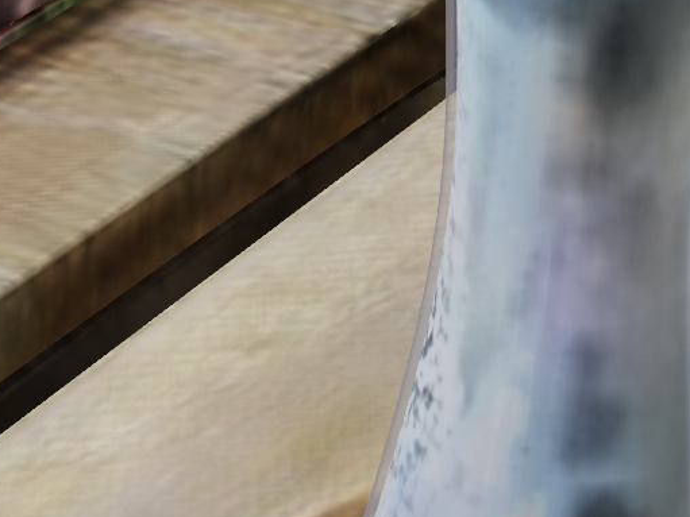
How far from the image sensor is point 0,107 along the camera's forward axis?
1.091 meters

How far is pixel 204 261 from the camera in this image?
1.113 m

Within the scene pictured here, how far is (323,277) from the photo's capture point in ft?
3.026

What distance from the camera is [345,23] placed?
45.30 inches

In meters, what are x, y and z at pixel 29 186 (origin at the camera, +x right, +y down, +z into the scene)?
(-0.067, -0.015, 1.055)

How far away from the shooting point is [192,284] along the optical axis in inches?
43.73

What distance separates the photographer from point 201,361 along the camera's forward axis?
88.8 centimetres

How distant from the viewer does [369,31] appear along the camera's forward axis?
114.7 centimetres

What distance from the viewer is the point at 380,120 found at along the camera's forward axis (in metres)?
1.184

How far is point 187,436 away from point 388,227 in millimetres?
98

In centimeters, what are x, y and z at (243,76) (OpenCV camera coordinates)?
(-2.3, -4.1, 111.8)

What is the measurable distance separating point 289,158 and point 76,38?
0.187 ft

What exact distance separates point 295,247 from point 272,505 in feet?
0.334

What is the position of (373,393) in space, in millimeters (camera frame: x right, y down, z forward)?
(5, 24, 882)

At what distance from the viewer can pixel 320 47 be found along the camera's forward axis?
3.727ft
